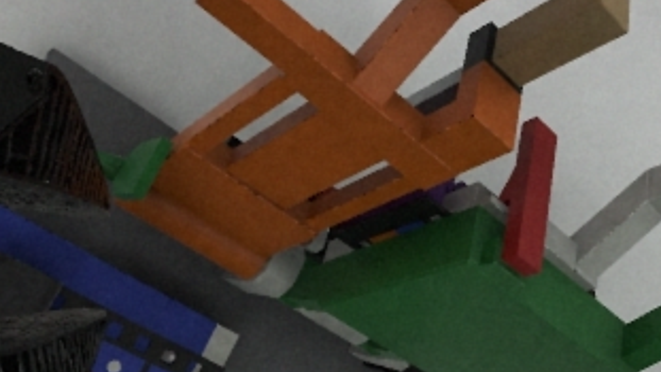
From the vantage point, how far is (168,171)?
0.27m

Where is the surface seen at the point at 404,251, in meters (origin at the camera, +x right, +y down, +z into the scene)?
(0.026, 0.023, 0.257)

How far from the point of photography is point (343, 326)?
0.32 m

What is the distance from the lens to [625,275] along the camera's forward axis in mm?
492

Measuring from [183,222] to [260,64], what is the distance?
10.2 cm

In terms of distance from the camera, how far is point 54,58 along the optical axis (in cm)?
29.8

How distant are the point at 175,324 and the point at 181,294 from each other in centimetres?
2.4

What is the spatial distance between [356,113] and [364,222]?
5.8cm

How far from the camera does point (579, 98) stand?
0.47 meters

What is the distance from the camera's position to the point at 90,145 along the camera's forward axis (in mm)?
181

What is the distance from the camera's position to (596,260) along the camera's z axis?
259mm

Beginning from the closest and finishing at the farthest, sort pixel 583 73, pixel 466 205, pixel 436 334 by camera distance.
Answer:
pixel 466 205 < pixel 436 334 < pixel 583 73

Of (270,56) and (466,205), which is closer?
(270,56)

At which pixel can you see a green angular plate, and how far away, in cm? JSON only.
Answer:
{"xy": [400, 290], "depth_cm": 25.4}

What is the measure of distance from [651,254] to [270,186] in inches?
13.60

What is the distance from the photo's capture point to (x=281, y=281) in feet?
0.99

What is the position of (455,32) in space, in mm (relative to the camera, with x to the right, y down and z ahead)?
(70, -84, 421)
